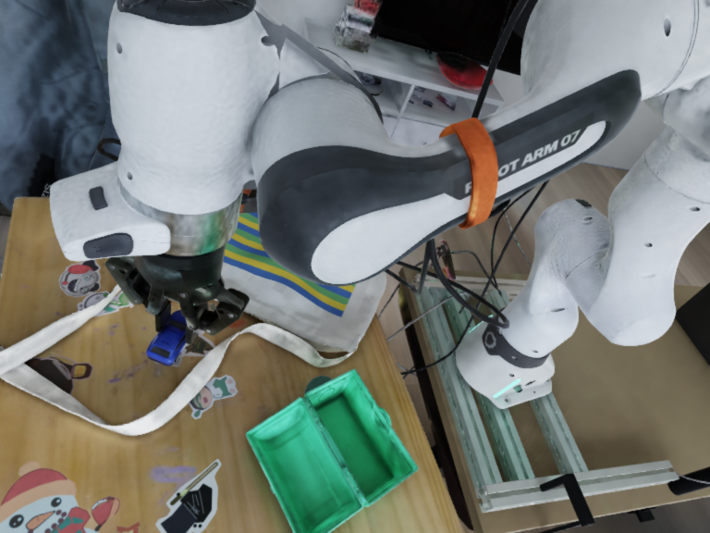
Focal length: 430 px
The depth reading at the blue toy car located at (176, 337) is 0.469 metres.
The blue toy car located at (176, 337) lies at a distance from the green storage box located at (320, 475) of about 0.230 metres.
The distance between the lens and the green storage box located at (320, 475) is 0.508 metres.
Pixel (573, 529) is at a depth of 1.592 metres.
